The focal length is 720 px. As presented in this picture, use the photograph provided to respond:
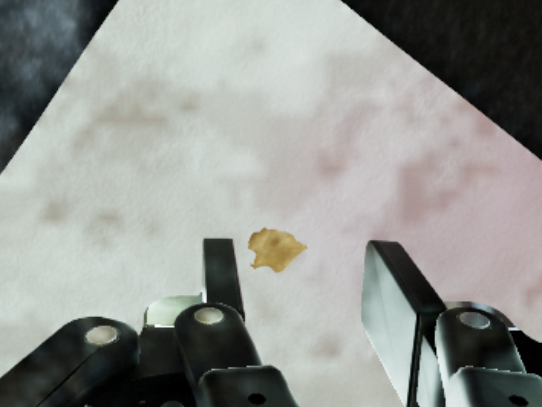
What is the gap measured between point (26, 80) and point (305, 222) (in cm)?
8.5

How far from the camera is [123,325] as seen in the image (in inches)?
4.72

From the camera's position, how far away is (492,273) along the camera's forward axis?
0.215 meters

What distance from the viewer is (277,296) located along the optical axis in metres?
0.210

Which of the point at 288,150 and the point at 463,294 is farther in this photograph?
the point at 463,294

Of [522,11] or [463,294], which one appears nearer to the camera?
[522,11]

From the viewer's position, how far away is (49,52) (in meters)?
0.183

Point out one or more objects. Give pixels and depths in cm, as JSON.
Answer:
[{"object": "small brown food crumb", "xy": [271, 256], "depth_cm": 20.5}]

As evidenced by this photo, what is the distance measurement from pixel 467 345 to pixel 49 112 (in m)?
0.119

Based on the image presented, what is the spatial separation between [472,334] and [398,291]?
0.083 ft

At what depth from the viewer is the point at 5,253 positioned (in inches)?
7.70

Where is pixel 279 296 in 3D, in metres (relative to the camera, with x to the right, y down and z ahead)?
(0.002, 0.027, 0.210)

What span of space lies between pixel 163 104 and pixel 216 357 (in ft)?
0.295

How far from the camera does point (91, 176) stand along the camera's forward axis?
0.632 ft

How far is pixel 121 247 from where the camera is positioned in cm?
19.9

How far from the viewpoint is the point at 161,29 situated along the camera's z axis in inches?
6.82

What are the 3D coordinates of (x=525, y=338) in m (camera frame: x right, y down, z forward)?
(0.046, 0.025, 0.135)
